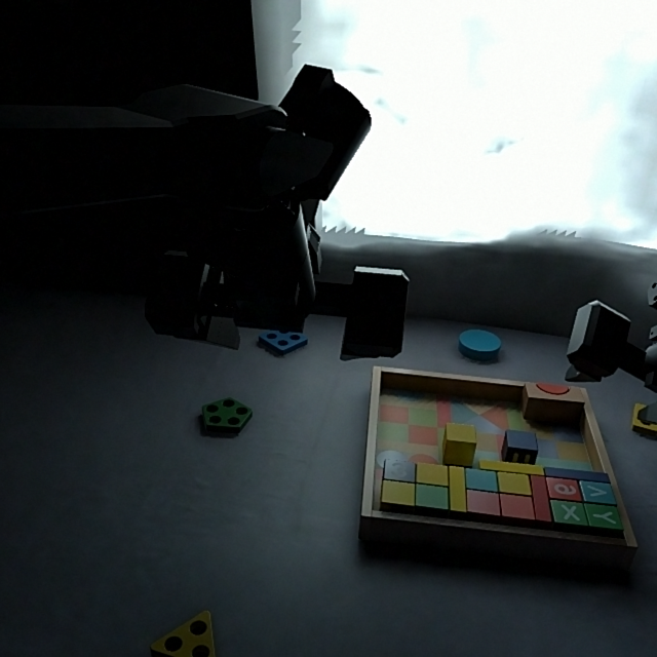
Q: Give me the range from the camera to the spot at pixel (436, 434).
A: ~81.1cm
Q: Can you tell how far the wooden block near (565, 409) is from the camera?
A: ~83.2cm
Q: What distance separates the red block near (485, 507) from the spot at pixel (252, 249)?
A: ~35.5cm
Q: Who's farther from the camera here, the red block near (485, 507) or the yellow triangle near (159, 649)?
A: the red block
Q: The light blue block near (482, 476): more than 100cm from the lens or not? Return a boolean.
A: false
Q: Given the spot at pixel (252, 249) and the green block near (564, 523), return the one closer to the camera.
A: the spot at pixel (252, 249)
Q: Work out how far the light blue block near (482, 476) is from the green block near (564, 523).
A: ~8.1cm
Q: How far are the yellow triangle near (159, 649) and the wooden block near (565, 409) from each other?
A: ~47.9cm
